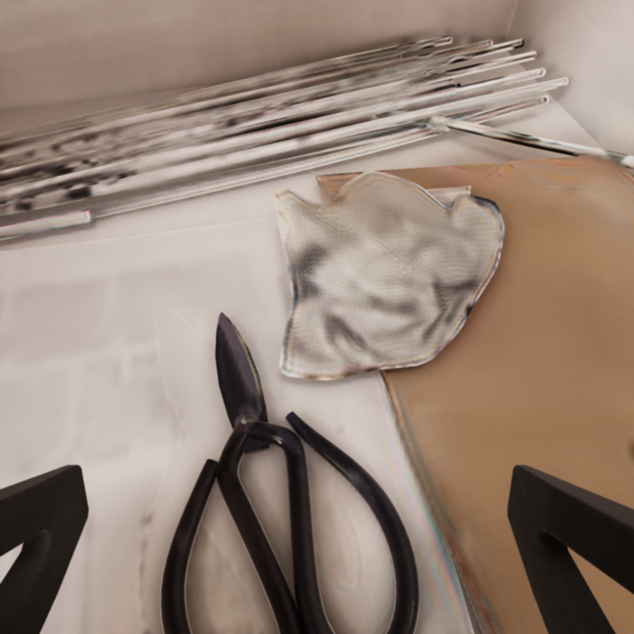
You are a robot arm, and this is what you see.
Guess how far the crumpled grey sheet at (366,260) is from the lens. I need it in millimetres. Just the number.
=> 201
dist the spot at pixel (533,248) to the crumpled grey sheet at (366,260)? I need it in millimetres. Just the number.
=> 104
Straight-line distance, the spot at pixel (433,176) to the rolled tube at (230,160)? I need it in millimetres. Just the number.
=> 127
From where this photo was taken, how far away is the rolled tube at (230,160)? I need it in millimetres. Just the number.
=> 297
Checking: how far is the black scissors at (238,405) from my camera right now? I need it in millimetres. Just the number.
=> 203
